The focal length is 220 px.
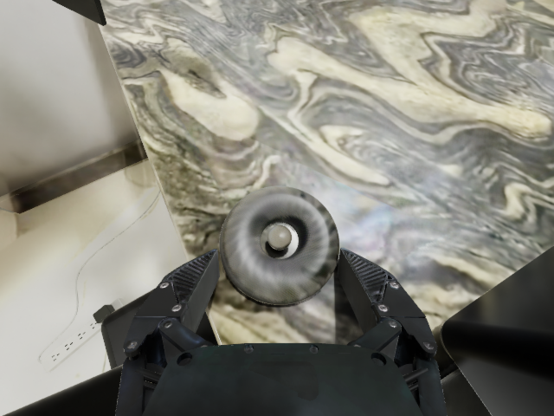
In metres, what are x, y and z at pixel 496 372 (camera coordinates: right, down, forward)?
(0.111, 0.083, 0.113)

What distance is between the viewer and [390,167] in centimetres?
23.3

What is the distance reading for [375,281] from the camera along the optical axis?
0.464 feet

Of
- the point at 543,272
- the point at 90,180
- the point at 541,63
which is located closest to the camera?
the point at 543,272

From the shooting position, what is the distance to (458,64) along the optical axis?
29.4cm

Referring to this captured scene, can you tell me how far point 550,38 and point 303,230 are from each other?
0.462 m

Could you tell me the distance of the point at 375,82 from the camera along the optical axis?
0.281 meters

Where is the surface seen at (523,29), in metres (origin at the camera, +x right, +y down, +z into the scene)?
(0.358, -0.260, 0.323)

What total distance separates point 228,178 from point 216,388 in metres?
0.183

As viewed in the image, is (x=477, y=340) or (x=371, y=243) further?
(x=371, y=243)

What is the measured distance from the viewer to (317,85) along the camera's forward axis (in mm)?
278

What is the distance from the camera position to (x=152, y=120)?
0.256m

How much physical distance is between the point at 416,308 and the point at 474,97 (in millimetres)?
294

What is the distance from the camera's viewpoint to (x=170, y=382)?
0.233ft

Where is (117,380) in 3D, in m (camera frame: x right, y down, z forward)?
(-0.256, 0.276, 0.356)

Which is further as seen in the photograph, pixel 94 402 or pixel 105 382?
pixel 105 382

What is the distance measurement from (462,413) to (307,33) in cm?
43.2

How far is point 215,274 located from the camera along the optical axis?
0.576 ft

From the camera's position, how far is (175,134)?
24.8 cm

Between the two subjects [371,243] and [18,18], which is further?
[18,18]

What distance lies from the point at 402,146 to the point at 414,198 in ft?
0.206

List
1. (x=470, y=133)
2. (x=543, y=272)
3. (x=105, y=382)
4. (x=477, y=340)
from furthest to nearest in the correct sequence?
(x=105, y=382) > (x=470, y=133) > (x=543, y=272) > (x=477, y=340)

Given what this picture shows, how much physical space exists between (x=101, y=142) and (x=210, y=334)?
1.023 m
